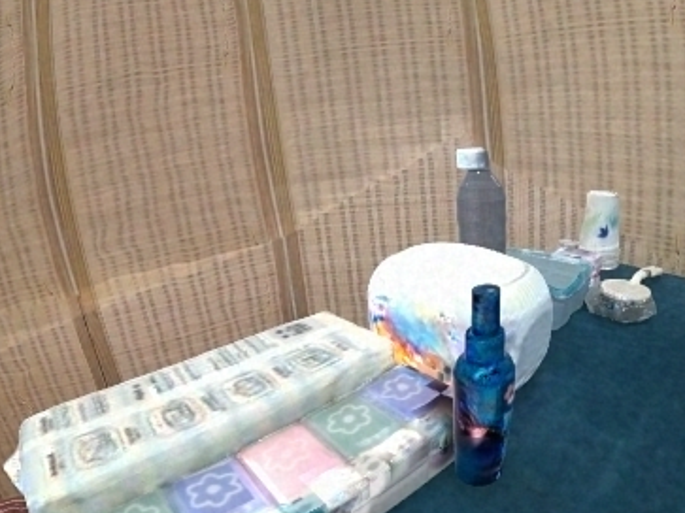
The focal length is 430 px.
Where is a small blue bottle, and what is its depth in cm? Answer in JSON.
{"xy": [484, 385], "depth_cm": 23.2}
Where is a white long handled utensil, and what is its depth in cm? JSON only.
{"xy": [631, 295], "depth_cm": 42.1}
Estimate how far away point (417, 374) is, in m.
0.34
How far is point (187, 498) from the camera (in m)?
0.22
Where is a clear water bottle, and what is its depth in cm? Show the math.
Pixel: (487, 202)
Edge pixels: (482, 152), (482, 246)
Size in the image = 246 − 152 = 94 px
Actual size ≈ 9.2 cm
Depth = focal length × actual size ÷ size in the image = 430 × 9.2 ÷ 94 = 42.1 cm
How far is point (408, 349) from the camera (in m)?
0.36
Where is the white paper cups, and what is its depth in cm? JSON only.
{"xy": [604, 219], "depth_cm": 58.0}
